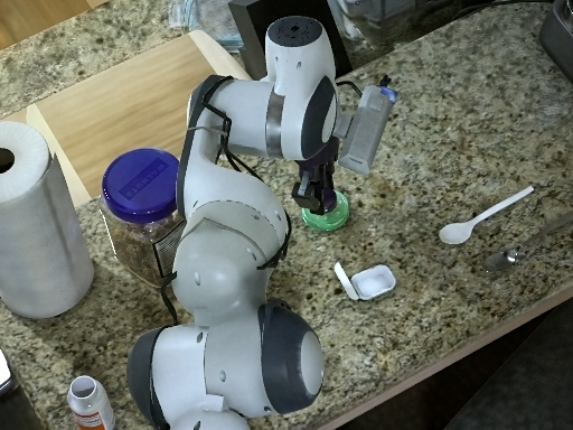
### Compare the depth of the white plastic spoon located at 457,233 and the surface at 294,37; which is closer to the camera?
The surface at 294,37

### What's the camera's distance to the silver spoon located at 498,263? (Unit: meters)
2.09 m

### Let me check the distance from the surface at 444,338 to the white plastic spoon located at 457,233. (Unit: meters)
0.18 m

